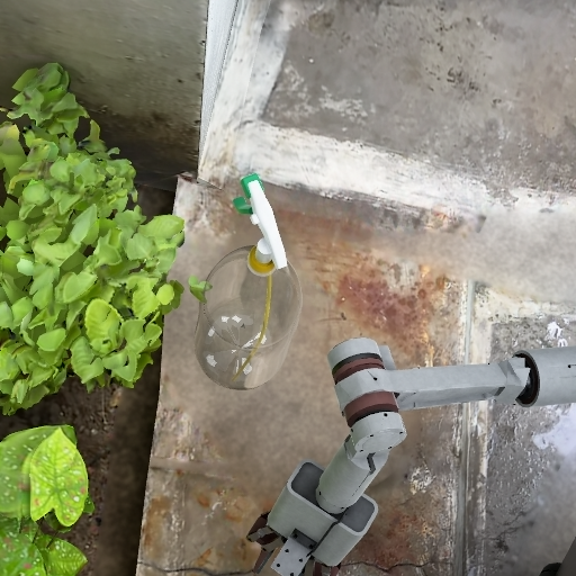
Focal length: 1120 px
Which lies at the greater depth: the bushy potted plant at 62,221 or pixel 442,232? Of the bushy potted plant at 62,221 and pixel 442,232, the one sitting further away is pixel 442,232.
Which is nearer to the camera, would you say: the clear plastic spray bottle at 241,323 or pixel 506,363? Of the clear plastic spray bottle at 241,323 and pixel 506,363, the lower depth value goes to pixel 506,363.
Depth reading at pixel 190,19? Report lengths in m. Judging by eye, pixel 190,19 is 1.16m from the camera.
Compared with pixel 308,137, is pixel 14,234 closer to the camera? yes
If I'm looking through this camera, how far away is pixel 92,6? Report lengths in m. The camera is separated from pixel 92,6 by 1.17m.
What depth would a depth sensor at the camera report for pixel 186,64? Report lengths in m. The range from the camera to pixel 186,64 is 1.25m.
